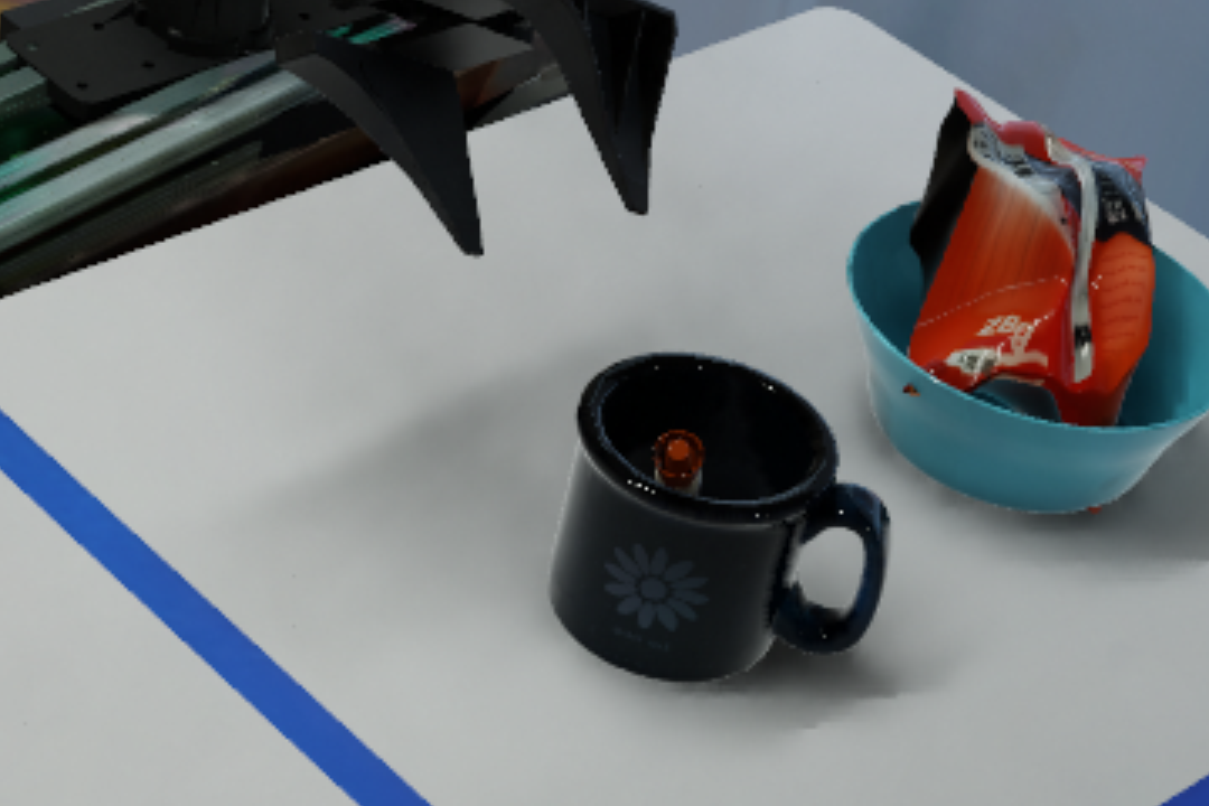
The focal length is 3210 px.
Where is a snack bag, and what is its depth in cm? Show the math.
Position in the image: (1032, 307)
Edges: (914, 224), (1151, 310)
Size in pixels = √((1151 − 914)² + (310 − 224)²) = 252 px
True size ≈ 10.9 cm
Distance from the camera = focal length × true size / size in pixels = 3210 × 10.9 / 252 = 138.8 cm
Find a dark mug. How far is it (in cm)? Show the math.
Position in the image: (703, 619)
Edges: (564, 495), (889, 554)
Size in pixels = √((889 − 564)² + (554 − 495)²) = 330 px
True size ≈ 12.8 cm
Distance from the camera = focal length × true size / size in pixels = 3210 × 12.8 / 330 = 124.5 cm
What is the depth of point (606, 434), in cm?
128.8
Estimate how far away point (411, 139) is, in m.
1.277
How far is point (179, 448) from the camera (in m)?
1.349
